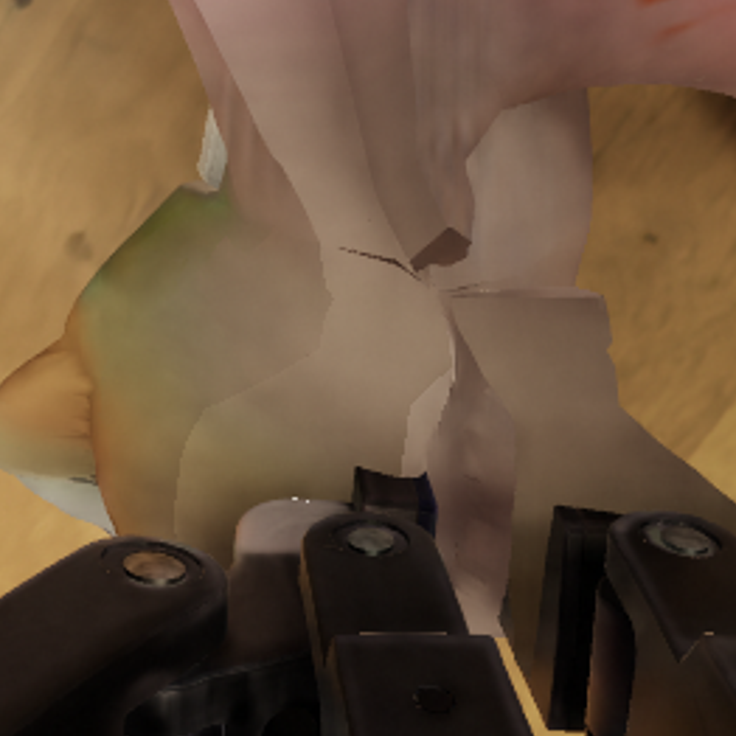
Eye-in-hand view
What depth does the camera see the spot at pixel (655, 330) at?
[1] 0.179m [2] 0.284m [3] 0.451m
Answer: 2
How far away from the viewer does the spot at pixel (327, 355) sit?
[1] 0.030m [2] 0.310m [3] 0.142m [4] 0.065m
Answer: 3
In terms of distance from the camera, by what margin does the spot at pixel (57, 434) exceed the spot at pixel (493, 88)?
[1] 0.018m [2] 0.031m [3] 0.054m
Answer: 2
How far do you reckon the spot at pixel (588, 71) is from the spot at pixel (57, 434)?
[1] 0.096m [2] 0.191m [3] 0.135m [4] 0.068m
Answer: 4
From the viewpoint of this shot, is the spot at pixel (594, 417) under 0.2m away?
[1] Yes [2] No
Answer: 1
Quick one: depth of the spot at pixel (588, 71)?
[1] 0.145m [2] 0.071m [3] 0.206m [4] 0.101m
Answer: 1
Report the depth value at the spot at pixel (299, 599).
[1] 0.129m [2] 0.776m [3] 0.234m [4] 0.426m
Answer: 1
